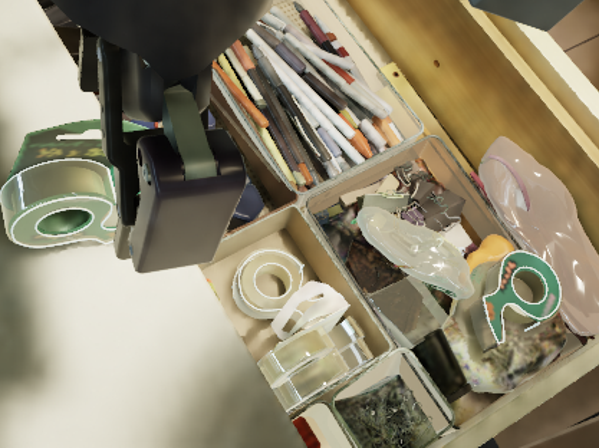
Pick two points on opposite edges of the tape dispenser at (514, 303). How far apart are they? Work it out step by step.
Real size ≈ 6.0 cm
Opposite edges: (494, 263), (528, 330)
Size in pixels = sqrt((528 - 494)^2 + (330 - 263)^2) = 75 px
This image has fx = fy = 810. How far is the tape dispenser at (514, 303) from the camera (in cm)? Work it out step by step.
Distance from the camera = focal length * real size / size in pixels = 810 * 6.0 / 75 = 64.8 cm
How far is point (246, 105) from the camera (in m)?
0.738
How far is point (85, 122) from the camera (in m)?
0.410
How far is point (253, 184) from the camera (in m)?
0.753
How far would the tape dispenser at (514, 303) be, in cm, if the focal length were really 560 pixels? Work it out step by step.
Distance from the camera = focal length * real size / size in pixels = 560 * 6.0 / 75 = 44.8 cm
